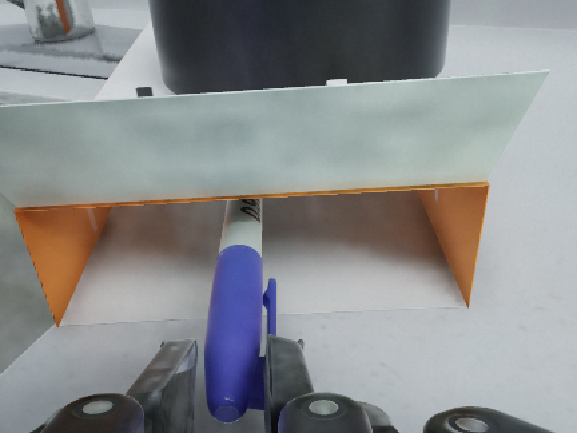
right shift needed to reach the faucet at (44, 16)? no
How far is the faucet at (44, 16) from me, looking through this camera? ~37.3 cm
With 8 cm more along my pointing direction, would I still be short of the marker at (237, 230)? no
